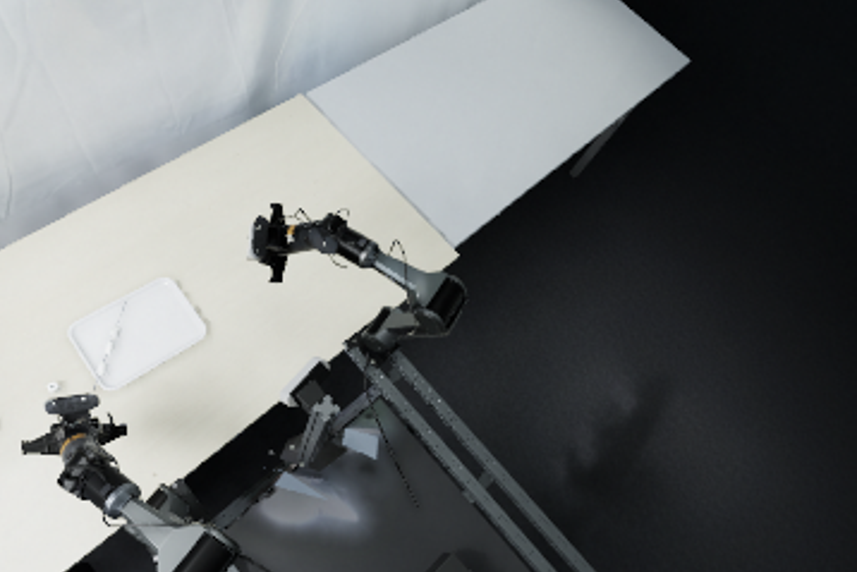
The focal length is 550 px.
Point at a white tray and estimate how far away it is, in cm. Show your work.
Pixel: (159, 338)
Edges: (118, 299), (157, 366)
Apparent size = √((157 - 118)² + (366 - 299)²) = 78 px
Real size ≈ 19.1 cm
Distance = focal length · real size / apparent size = 550 · 19.1 / 78 = 134.7 cm
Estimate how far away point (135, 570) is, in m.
1.731
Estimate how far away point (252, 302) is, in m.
1.381
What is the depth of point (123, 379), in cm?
123.7
